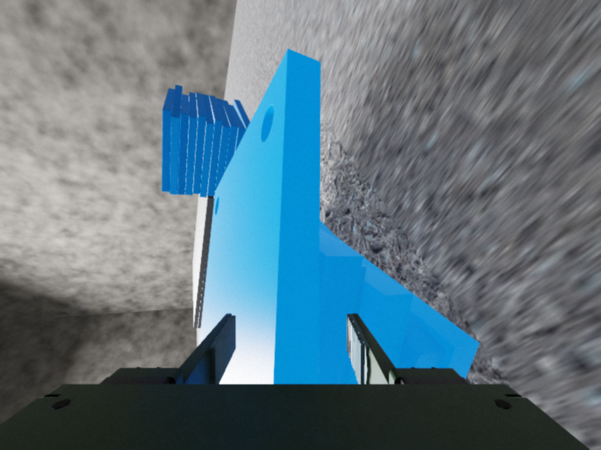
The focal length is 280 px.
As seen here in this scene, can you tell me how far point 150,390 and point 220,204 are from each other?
1.537ft

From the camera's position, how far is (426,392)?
9.2cm

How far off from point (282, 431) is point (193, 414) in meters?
0.027

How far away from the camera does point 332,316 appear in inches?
9.69

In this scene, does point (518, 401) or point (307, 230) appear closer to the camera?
point (518, 401)

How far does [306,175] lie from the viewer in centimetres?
24.9

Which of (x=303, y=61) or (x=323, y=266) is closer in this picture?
(x=323, y=266)

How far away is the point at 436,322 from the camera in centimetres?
32.0

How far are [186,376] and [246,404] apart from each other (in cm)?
4.4

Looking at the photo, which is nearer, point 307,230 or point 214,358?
point 214,358

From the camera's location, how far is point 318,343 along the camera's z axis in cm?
21.9

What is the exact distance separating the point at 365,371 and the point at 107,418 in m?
0.110

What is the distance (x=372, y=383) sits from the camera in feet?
0.446

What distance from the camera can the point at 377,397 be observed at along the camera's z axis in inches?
3.53

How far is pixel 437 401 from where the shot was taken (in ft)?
0.288

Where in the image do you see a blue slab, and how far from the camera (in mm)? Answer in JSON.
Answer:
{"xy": [450, 336], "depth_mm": 298}

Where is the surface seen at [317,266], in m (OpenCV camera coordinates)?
(0.014, 0.034, 0.233)

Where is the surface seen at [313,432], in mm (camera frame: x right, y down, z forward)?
(3, 55, 75)
